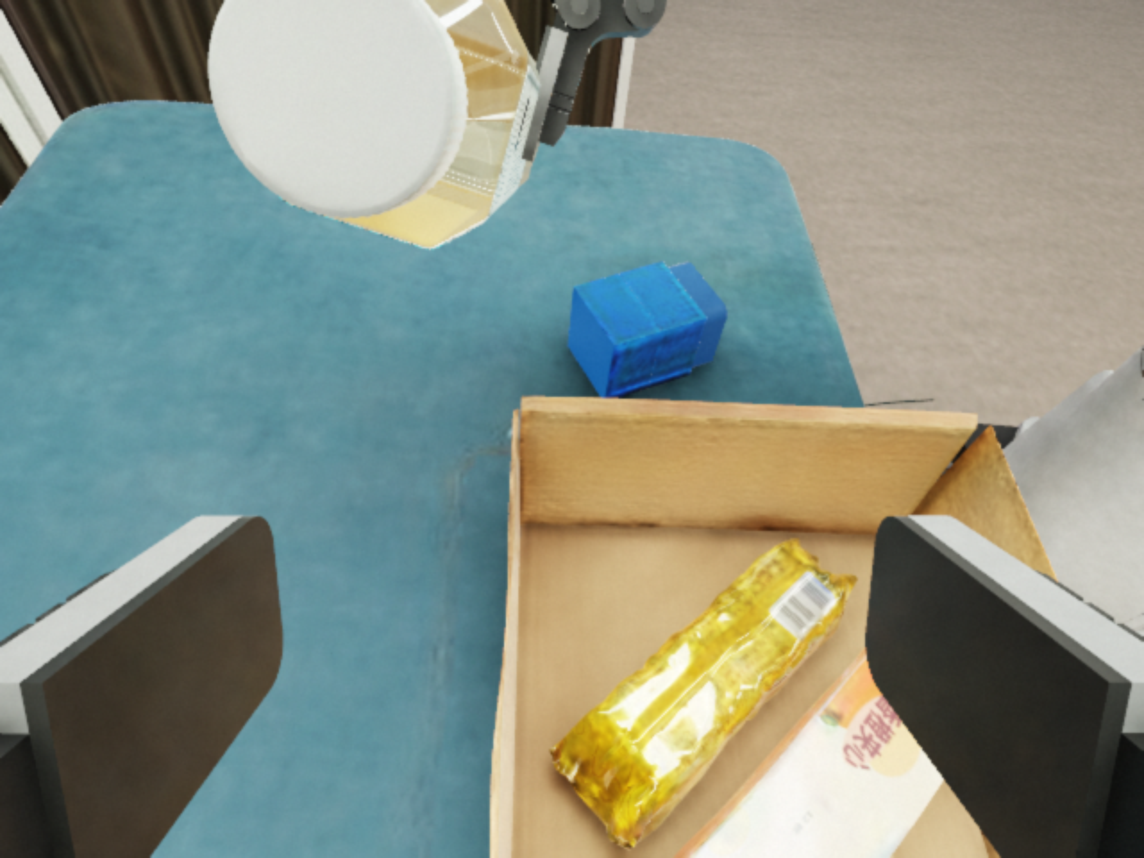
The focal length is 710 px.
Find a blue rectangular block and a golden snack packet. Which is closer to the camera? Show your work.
Blue rectangular block: at (655, 322), depth ≈ 48.4 cm
Golden snack packet: at (635, 773), depth ≈ 32.6 cm
Depths: 32.6 < 48.4
Closer: golden snack packet
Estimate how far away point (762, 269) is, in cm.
62.3
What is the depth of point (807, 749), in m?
0.297
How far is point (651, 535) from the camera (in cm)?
45.1
